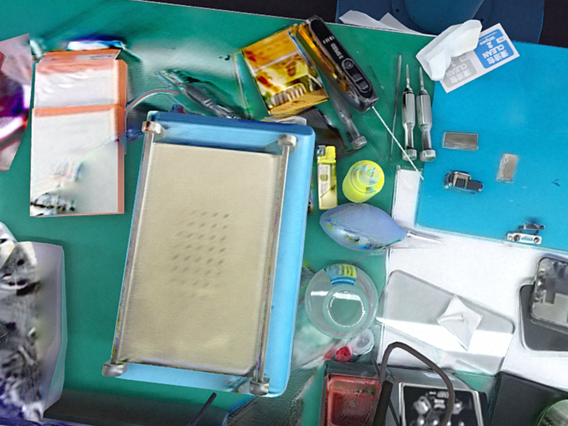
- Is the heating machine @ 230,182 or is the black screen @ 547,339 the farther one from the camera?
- The black screen
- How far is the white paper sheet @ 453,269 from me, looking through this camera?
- 478 mm
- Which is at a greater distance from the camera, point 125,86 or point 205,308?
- Point 125,86
